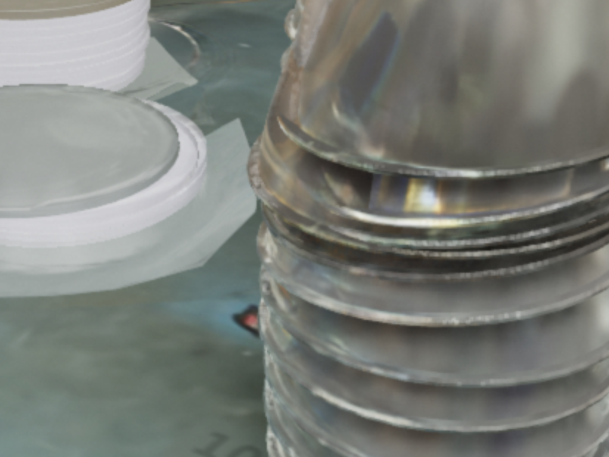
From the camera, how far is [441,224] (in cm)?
22.1

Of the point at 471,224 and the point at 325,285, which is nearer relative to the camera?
the point at 471,224

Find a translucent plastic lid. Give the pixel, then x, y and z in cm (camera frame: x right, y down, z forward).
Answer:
[115,145], at (-5.4, -2.4, 36.6)

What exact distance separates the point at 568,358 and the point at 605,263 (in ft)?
0.06

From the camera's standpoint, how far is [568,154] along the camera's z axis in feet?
0.72

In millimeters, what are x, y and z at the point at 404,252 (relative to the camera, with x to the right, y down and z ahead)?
(17, 4, 225)

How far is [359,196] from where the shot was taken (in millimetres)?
229

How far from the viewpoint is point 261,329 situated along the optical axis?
26.9 centimetres

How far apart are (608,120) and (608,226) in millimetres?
20

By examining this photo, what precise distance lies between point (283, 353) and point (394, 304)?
0.118 feet

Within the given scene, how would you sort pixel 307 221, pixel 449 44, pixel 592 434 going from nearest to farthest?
pixel 449 44 < pixel 307 221 < pixel 592 434

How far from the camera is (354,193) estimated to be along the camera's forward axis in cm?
22.9

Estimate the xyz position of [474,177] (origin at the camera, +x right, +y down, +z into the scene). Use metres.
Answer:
(0.028, -0.008, 0.216)

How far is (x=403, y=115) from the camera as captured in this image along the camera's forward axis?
218 mm

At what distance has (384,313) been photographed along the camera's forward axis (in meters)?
0.23

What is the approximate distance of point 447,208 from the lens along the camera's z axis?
0.22 metres

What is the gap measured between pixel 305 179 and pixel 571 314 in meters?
0.06

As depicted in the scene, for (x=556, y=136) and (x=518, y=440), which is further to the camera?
(x=518, y=440)
